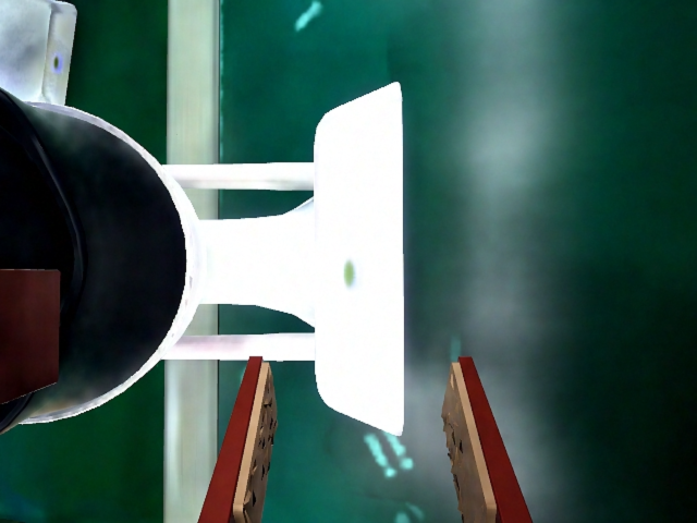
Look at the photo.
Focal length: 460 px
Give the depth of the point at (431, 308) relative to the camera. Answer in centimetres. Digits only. 26.8
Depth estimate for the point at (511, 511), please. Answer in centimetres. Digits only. 9.0
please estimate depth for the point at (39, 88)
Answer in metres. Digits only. 0.333
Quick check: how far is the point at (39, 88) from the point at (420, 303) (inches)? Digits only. 12.3
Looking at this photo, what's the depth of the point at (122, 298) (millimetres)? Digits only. 125
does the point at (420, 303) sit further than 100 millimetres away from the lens yes
